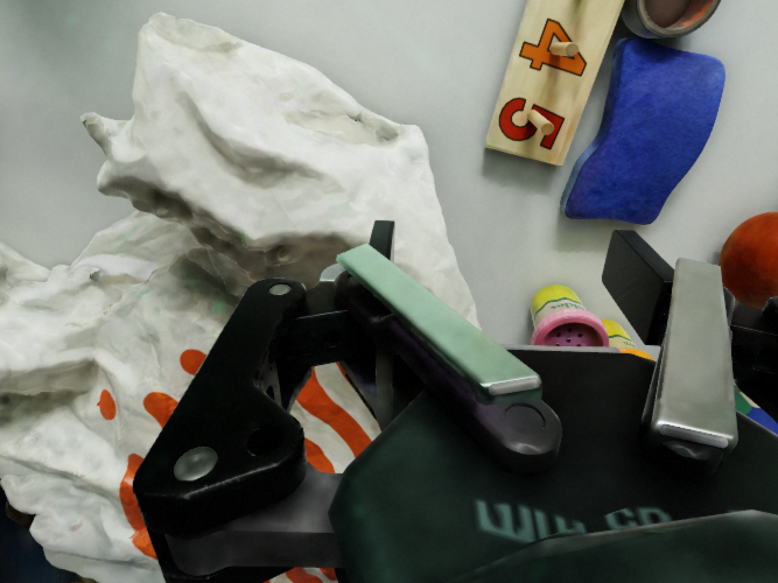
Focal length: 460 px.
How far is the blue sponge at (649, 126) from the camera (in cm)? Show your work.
Physical size ≈ 10.8 cm
Edge pixels: (616, 220), (677, 50)
Size in the image = √((677 - 616)² + (220 - 50)²) = 181 px
Depth = focal length · physical size / size in the image = 460 · 10.8 / 181 = 27.4 cm
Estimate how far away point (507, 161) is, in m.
0.319
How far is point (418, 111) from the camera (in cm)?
31.0
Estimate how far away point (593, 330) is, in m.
0.315
